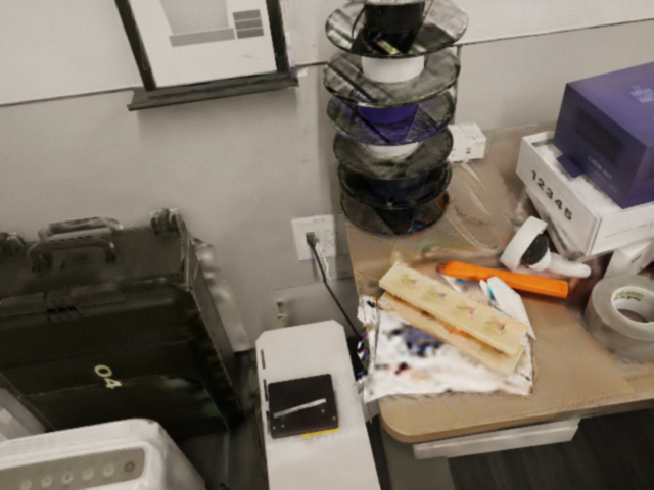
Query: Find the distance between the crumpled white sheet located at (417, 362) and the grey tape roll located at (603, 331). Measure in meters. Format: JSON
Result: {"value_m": 0.26}
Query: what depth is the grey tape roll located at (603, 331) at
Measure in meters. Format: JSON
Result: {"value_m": 0.73}
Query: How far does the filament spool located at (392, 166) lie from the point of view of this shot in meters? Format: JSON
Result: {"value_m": 0.86}
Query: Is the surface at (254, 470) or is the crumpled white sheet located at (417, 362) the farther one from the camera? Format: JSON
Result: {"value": "surface at (254, 470)"}
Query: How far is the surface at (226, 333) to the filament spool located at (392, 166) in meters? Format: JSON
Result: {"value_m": 0.89}
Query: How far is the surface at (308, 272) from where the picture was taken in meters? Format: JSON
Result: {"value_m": 1.42}
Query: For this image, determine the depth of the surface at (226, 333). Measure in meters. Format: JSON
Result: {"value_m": 1.56}
